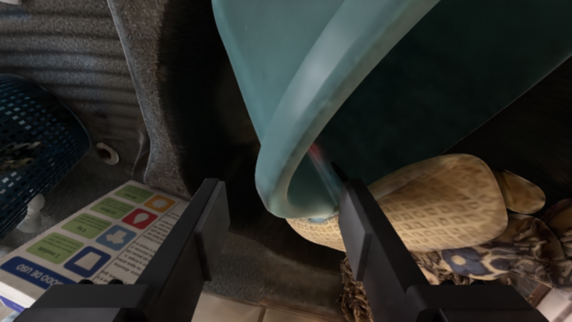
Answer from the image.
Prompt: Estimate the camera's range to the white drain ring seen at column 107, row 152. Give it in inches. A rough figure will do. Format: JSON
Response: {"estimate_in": 19}

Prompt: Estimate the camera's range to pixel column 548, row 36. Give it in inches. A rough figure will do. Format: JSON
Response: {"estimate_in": 7}

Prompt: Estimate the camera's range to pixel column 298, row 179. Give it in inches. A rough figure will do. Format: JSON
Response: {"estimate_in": 8}

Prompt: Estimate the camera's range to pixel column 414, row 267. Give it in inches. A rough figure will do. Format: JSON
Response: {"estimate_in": 3}

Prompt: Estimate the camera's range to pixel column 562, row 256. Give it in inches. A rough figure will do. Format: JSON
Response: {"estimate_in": 8}

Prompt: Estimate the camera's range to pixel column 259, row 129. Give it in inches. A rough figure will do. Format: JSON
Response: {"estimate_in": 5}

